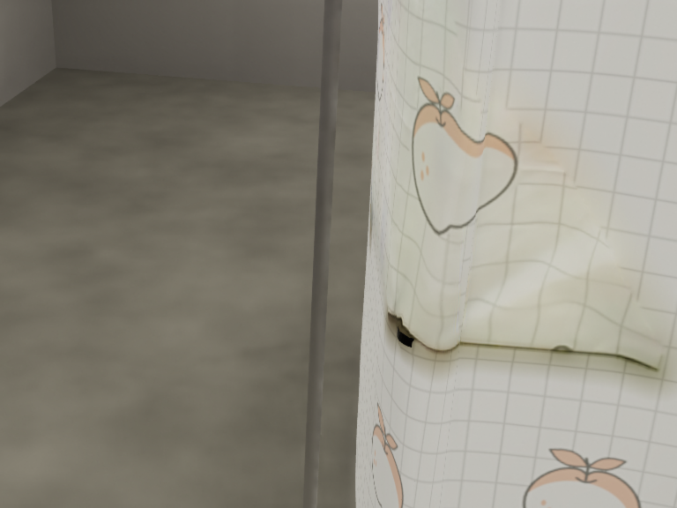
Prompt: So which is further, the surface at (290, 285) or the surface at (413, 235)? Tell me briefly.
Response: The surface at (290, 285), I'd say.

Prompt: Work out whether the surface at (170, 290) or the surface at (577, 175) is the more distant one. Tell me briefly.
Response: The surface at (170, 290) is farther.

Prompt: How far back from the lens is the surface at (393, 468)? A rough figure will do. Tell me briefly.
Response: The camera is 1.8 meters from the surface at (393, 468).

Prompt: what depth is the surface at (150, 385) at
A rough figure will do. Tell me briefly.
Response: Somewhere near 2.8 meters.

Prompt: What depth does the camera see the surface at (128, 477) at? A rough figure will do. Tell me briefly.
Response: 2.5 meters from the camera.

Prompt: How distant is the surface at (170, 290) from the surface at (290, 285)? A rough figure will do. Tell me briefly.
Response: approx 0.4 meters

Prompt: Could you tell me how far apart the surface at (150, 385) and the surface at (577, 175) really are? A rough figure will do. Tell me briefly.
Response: They're about 1.6 meters apart.

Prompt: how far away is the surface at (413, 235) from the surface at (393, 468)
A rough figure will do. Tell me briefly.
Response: approx 0.4 meters

